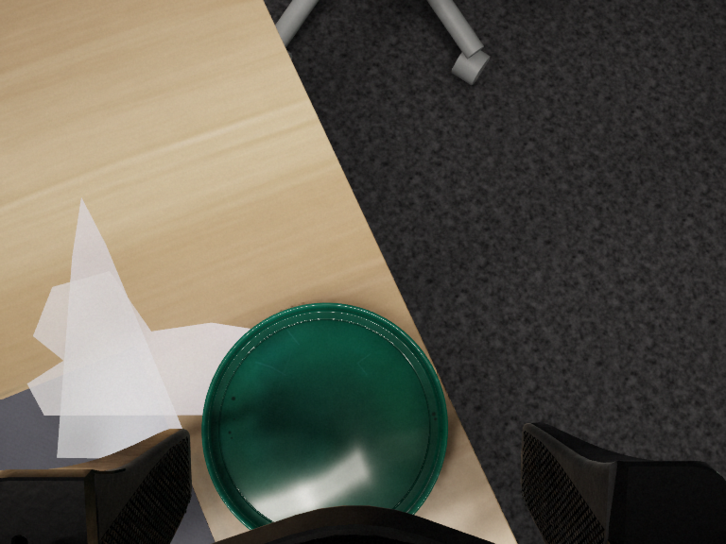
The distance from the camera to point column 678, row 110 is 1127 mm.
The distance from the camera to point column 605, row 212 is 1069 mm.
The distance from the camera to the green round disc located at column 339, row 415 is 243 mm.
The distance from the camera to point column 20, row 309 is 247 mm.
The distance from the camera to point column 157, row 207 is 261 mm.
